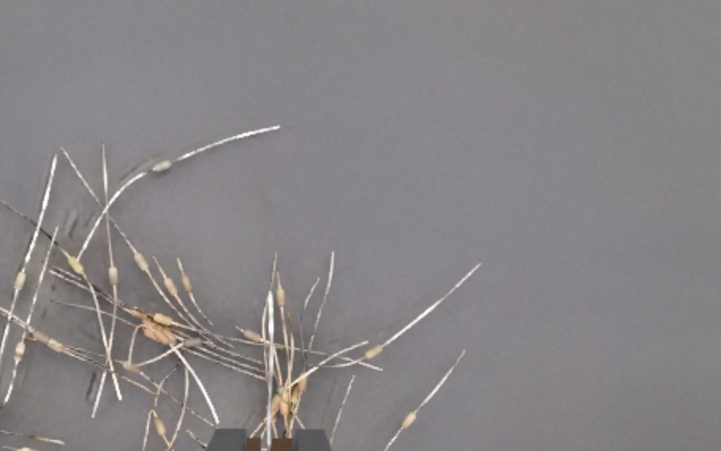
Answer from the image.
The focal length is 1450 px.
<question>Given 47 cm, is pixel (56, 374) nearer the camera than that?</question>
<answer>Yes</answer>
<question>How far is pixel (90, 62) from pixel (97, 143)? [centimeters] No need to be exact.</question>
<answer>2 cm</answer>
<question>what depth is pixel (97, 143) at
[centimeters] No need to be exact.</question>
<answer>32 cm</answer>
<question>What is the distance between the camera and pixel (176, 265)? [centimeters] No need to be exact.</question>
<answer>32 cm</answer>
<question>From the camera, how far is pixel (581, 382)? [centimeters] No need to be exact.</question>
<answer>32 cm</answer>
